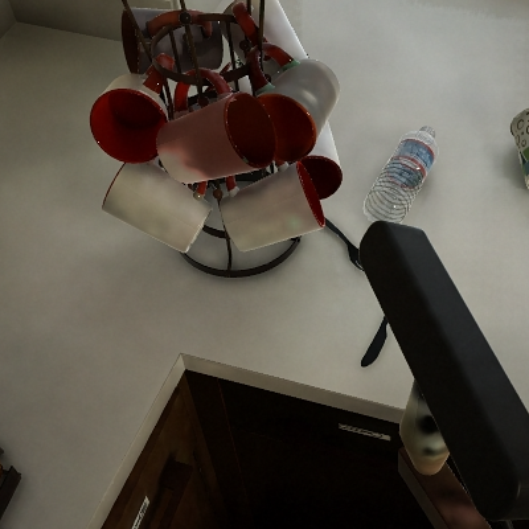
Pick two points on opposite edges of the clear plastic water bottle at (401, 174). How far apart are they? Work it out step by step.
Actual size ≈ 6.2 cm
Opposite edges: (384, 165), (421, 185)
Apparent size = √((421 - 384)² + (185 - 165)²) = 42 px
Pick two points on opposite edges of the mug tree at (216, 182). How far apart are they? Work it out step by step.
Actual size ≈ 34.4 cm
Opposite edges: (216, 13), (216, 276)
Apparent size = 276 - 13 = 263 px
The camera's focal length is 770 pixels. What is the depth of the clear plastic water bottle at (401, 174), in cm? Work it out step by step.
Depth = focal length × actual size / apparent size = 770 × 6.2 / 42 = 113.7 cm
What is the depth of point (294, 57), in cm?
94.3
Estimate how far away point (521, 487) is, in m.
0.309
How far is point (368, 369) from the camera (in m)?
0.979
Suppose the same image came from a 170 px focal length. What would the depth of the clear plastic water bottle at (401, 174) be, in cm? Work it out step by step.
Depth = focal length × actual size / apparent size = 170 × 6.2 / 42 = 25.1 cm
